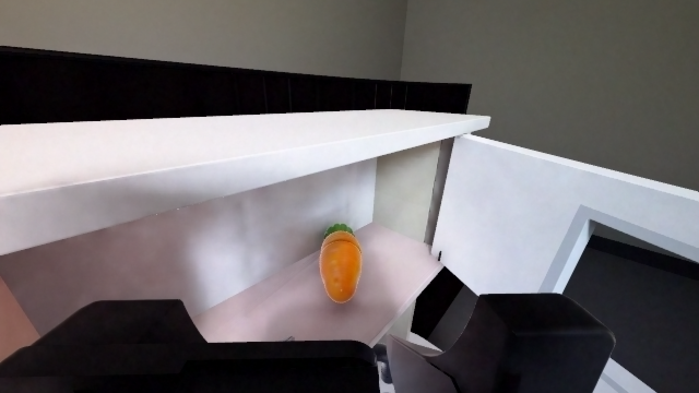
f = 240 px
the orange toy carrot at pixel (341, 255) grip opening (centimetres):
3.3
